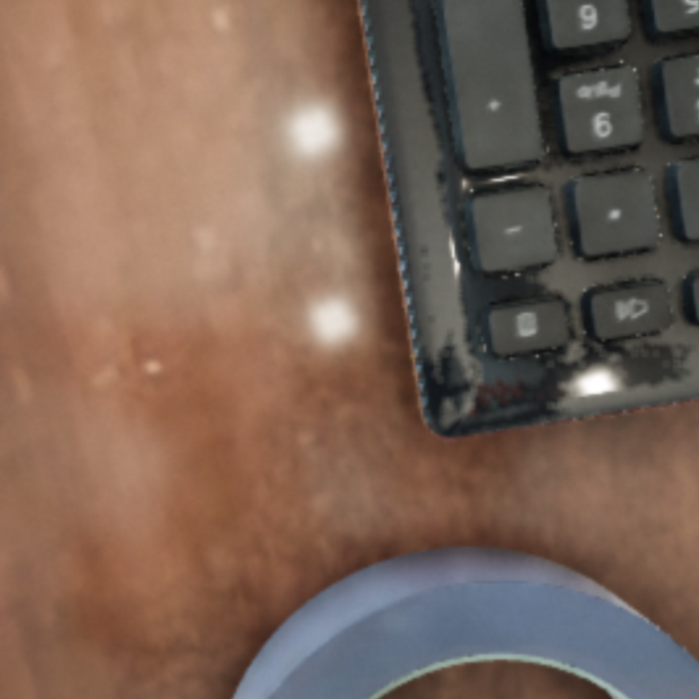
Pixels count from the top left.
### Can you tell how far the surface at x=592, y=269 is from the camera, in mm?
195 mm, roughly.

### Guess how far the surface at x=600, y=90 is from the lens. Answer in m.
Estimated at 0.193 m.

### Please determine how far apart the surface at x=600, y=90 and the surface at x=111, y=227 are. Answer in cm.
Roughly 9.8 cm.

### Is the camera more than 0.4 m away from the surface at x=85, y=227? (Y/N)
N

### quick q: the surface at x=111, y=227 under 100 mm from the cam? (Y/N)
N

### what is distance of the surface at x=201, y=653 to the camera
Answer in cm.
21.4 cm, roughly.

